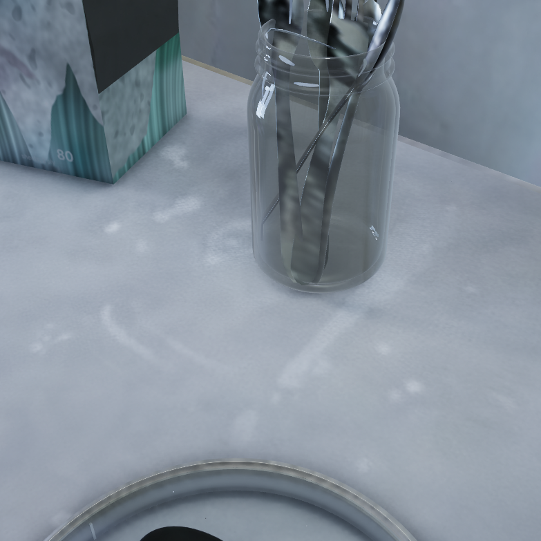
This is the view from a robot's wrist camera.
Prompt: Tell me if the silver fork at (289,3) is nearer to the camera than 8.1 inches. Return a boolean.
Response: False

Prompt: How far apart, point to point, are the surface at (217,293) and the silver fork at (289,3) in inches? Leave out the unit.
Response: 6.3

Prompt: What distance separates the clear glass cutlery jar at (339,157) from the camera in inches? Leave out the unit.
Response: 13.9

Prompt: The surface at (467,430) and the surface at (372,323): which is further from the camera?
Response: surface at (372,323)

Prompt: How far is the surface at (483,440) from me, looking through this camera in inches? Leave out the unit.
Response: 13.1

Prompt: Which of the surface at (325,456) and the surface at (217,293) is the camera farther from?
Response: surface at (217,293)

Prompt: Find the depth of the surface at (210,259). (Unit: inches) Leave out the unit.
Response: 17.3

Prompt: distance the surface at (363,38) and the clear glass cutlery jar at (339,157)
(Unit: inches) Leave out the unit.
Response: 2.7

